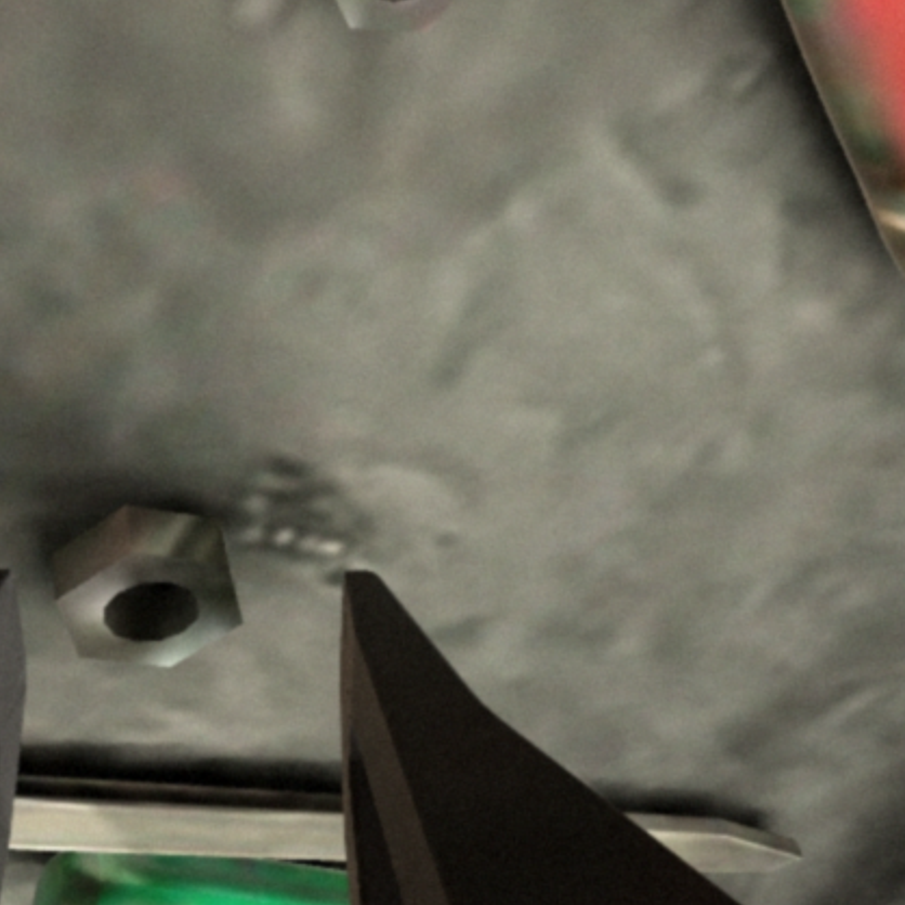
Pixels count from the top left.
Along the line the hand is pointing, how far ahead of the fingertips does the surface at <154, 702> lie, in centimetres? The along-axis distance from the fingertips to the surface at <154, 702> works out to 1.6 cm.
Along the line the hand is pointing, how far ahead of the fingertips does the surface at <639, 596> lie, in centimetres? The along-axis distance from the fingertips to the surface at <639, 596> works out to 1.7 cm.
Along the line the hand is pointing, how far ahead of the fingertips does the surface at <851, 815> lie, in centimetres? The along-axis distance from the fingertips to the surface at <851, 815> works out to 3.3 cm.
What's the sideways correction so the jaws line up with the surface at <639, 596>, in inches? The TCP must translate sideways to align with the surface at <639, 596>, by 2.0 in to the right.
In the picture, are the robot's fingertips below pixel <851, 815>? No.
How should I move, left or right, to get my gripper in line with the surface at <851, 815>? From the hand's current position, the surface at <851, 815> is to the right.
